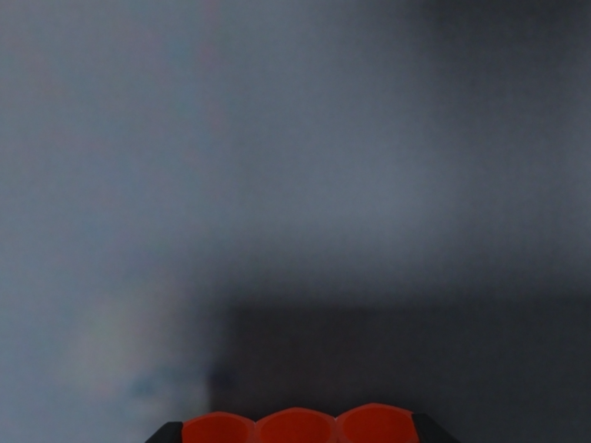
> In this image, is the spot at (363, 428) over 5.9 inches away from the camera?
No
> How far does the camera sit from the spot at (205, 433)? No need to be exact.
4 inches
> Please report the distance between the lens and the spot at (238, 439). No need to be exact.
4 inches
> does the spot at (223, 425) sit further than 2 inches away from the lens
Yes
